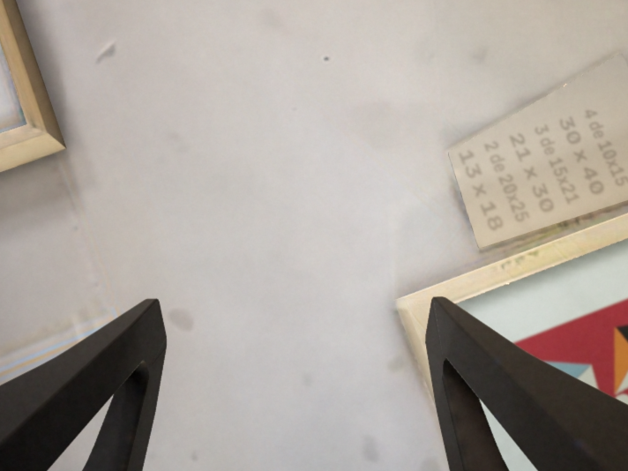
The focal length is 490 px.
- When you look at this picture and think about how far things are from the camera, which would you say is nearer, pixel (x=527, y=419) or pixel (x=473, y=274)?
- Depth-wise, of pixel (x=527, y=419) and pixel (x=473, y=274), the nearer is pixel (x=527, y=419).
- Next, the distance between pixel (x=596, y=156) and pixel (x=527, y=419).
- In the real scene, pixel (x=596, y=156) and pixel (x=527, y=419) are separated by 20.2cm, point to point.
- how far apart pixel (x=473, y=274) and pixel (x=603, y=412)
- The straight-line distance between pixel (x=473, y=274) and pixel (x=603, y=412) is 13.8cm.
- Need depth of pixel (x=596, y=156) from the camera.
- As far as I can tell, pixel (x=596, y=156) is 23.2cm from the camera.
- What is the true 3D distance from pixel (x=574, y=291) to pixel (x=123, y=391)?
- The distance separating pixel (x=574, y=291) and pixel (x=123, y=391) is roughly 18.0cm.
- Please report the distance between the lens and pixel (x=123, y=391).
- The image puts pixel (x=123, y=391) at a depth of 10.3cm.
